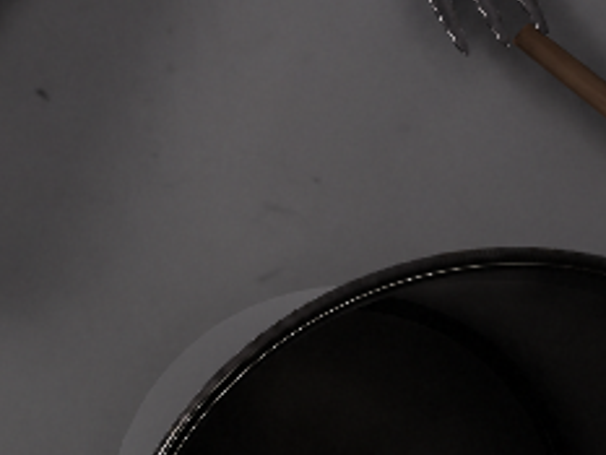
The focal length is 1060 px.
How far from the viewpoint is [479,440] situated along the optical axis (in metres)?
0.181

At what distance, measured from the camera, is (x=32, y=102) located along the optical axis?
22.2 cm

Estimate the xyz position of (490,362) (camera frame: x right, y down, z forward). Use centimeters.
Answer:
(3.0, 2.2, 18.3)

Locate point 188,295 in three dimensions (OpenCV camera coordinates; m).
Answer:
(-0.024, 0.014, 0.224)

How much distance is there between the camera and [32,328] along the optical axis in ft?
0.711

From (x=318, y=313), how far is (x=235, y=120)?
13.3 cm

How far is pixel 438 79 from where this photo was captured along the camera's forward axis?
9.45 inches

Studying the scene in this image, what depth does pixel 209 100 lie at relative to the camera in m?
0.229

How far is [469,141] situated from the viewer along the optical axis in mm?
240

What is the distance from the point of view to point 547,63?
23.9cm

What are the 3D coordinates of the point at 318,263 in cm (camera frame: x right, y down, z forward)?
(0.3, 0.8, 23.0)

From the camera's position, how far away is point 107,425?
21.8 cm

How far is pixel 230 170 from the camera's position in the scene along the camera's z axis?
229mm
